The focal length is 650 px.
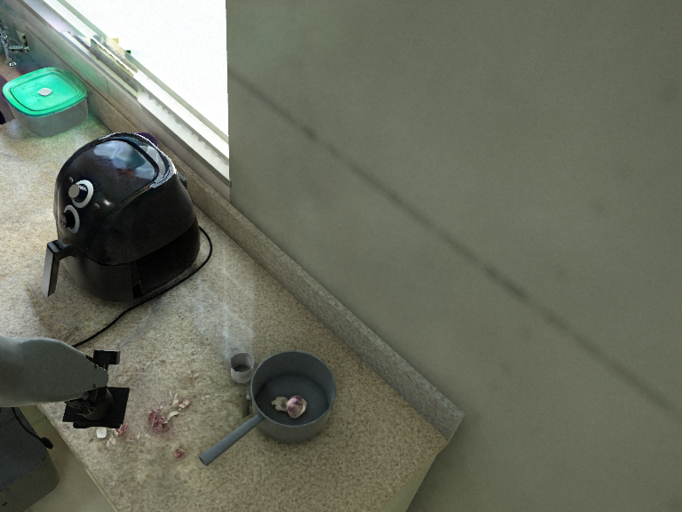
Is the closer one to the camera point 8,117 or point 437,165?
point 437,165

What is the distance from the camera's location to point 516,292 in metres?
1.017

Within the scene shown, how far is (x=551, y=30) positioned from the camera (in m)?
0.759

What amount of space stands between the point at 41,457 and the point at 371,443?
1083 mm

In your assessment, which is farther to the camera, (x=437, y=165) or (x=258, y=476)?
(x=258, y=476)

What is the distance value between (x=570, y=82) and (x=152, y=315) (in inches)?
41.08

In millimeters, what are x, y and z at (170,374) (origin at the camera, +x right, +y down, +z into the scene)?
(-363, 252, 1375)

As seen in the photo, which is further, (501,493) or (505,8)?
(501,493)

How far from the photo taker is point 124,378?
1357 millimetres

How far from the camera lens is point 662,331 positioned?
0.852m

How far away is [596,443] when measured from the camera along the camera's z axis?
1.054 m

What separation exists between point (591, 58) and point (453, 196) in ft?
1.065

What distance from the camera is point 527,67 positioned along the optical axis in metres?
0.805

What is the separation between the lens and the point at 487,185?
0.949m

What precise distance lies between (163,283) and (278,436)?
46.1cm

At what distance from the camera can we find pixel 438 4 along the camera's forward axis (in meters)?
0.856

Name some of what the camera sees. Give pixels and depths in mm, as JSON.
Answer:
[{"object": "garlic bulb", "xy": [290, 404], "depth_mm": 1350}, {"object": "green lidded tub", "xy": [67, 123], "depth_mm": 1830}, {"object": "air fryer basket handle", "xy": [51, 254], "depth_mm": 1368}, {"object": "grey saucepan", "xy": [297, 375], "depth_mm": 1405}, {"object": "small grey container", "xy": [244, 374], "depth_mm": 1351}, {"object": "black air fryer", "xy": [112, 212], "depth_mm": 1310}]

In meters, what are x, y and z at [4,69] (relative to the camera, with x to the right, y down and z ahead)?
(-1.043, -0.577, 2.007)
